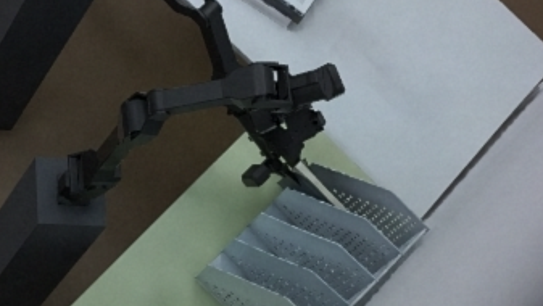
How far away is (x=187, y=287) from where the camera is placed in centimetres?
420.3

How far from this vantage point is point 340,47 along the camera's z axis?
14.907 ft

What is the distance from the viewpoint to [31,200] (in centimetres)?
416.0

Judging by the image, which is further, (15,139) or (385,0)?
(15,139)

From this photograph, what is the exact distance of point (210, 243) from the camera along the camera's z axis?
425.4 centimetres

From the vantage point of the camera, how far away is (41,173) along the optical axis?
414.0cm

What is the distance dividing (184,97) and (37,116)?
4.425ft

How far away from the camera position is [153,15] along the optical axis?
5228mm

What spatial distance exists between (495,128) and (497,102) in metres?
0.063

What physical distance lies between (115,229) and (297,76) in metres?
1.341

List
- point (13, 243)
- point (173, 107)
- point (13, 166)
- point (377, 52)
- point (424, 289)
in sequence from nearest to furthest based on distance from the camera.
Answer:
point (424, 289) < point (173, 107) < point (13, 243) < point (377, 52) < point (13, 166)

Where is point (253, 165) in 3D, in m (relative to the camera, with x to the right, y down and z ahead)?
(-0.036, 0.024, 4.216)

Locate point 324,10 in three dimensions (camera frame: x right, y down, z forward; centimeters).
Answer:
(11.6, -31.0, 456.3)

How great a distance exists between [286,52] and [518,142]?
610mm

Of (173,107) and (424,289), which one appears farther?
(173,107)

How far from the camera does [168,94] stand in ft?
12.277

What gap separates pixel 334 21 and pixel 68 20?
0.582 metres

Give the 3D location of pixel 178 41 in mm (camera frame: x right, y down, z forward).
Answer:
(-233, -279, 5225)

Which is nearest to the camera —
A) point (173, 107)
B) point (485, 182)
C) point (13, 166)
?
point (173, 107)

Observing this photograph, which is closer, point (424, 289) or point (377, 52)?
point (424, 289)

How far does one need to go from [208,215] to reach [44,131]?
86.3 cm

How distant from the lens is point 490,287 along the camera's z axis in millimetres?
2762

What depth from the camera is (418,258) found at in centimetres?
392.5
